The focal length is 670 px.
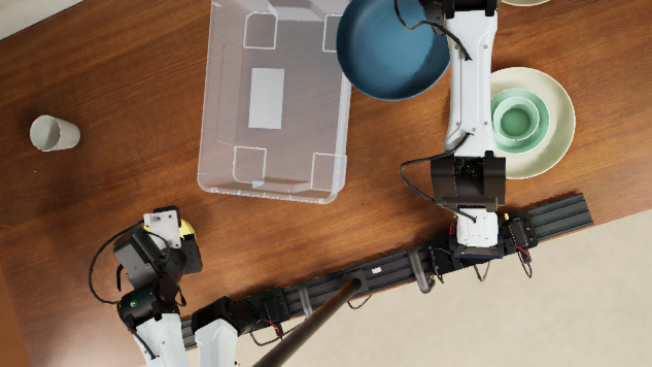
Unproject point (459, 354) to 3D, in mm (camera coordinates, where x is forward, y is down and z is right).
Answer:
(2017, 512, 402)

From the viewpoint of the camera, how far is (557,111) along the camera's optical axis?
1227mm

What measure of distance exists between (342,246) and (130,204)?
0.483 m

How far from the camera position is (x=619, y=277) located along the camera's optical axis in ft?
6.236

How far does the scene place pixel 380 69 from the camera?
1147mm

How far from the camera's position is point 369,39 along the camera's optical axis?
1.154m

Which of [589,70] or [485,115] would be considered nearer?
[485,115]

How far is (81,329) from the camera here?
150.0 centimetres

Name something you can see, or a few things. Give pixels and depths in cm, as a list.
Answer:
- mint green cup (519,117): 124.4 cm
- grey cup (42,131): 146.0 cm

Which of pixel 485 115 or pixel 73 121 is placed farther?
pixel 73 121

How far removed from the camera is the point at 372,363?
2.086 m

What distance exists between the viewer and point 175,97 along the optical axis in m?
1.435

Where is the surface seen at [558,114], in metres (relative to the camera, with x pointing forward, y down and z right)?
(1.227, -0.125, 0.425)

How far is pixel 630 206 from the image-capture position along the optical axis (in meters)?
1.208

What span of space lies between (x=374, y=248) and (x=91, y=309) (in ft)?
2.156

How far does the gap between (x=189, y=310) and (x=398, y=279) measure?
1.505 feet

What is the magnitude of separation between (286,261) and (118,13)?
2.146 ft

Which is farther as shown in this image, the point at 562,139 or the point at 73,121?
the point at 73,121
